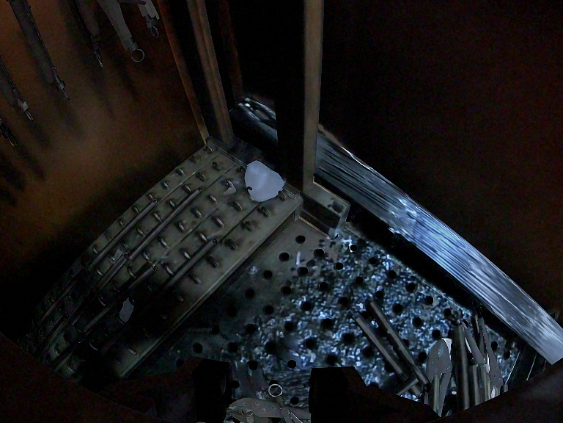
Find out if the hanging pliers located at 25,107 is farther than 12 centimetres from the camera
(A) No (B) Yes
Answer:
(B) Yes
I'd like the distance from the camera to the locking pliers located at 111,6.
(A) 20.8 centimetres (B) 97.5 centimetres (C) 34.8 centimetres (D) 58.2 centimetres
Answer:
(A) 20.8 centimetres
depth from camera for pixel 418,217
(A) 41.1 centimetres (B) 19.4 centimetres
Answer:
(A) 41.1 centimetres
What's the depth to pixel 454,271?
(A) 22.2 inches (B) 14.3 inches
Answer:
(B) 14.3 inches
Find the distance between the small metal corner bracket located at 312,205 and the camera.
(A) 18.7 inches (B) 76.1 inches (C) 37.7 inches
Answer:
(A) 18.7 inches
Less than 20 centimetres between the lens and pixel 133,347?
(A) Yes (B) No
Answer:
(B) No
